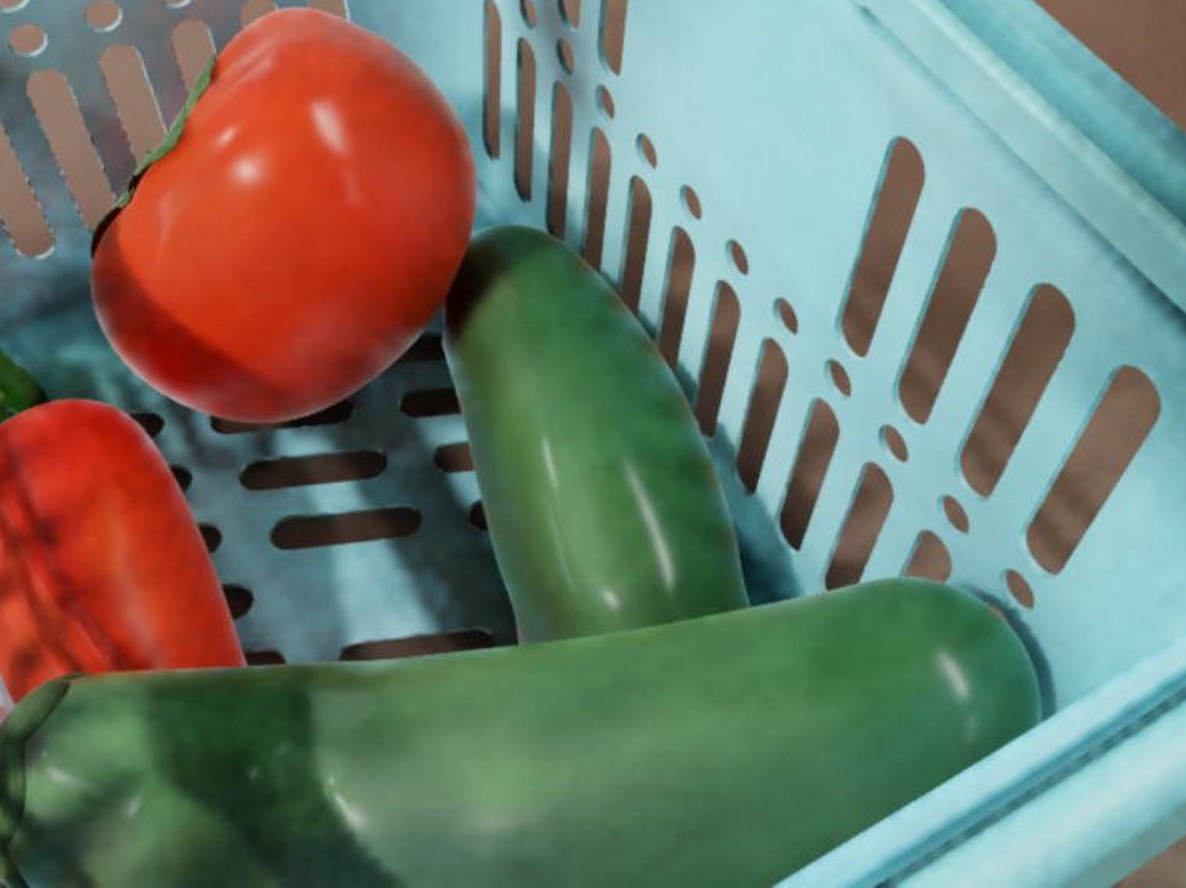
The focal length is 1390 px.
Q1. What width must the gripper clear to close on the red tomato at <339, 160>? Report lengths in m. A rough figure will do. Just the number.
A1. 0.06

Q2. If I'm looking through this camera, how far away is the red tomato at <339, 160>? Report lengths in m. A rough figure will do. Just the number.
A2. 0.26

